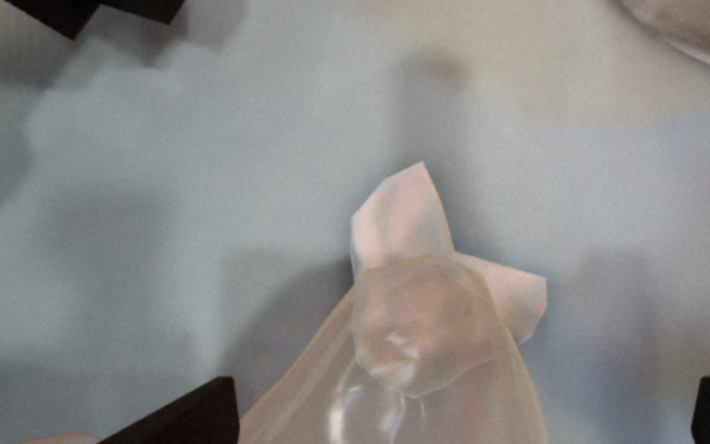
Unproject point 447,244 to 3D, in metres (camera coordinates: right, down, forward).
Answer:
(0.031, 0.007, 0.148)

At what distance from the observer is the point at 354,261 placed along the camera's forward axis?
0.511ft

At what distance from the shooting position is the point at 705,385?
0.278 feet

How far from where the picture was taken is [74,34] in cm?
13.9

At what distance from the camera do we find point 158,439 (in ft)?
0.238

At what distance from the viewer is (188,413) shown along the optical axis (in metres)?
0.080

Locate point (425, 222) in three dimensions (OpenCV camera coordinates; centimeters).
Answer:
(2.4, 0.0, 14.8)

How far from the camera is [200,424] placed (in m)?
0.085

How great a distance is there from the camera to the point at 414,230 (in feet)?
0.485

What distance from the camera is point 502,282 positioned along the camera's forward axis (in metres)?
0.142

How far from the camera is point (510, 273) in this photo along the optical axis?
143 millimetres
